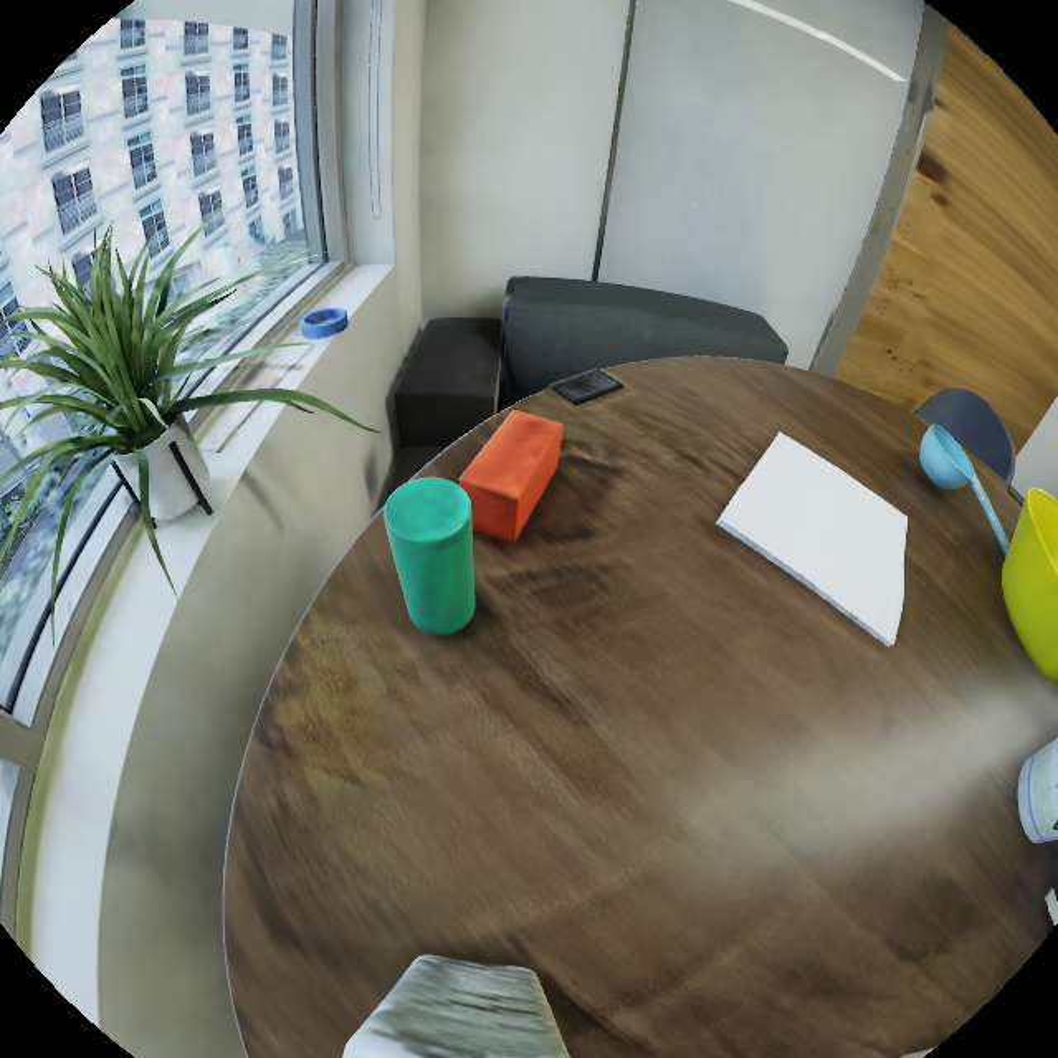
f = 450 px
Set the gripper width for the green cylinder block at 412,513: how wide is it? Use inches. 1.0
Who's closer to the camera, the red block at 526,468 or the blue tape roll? red block
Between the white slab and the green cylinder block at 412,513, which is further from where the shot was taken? white slab
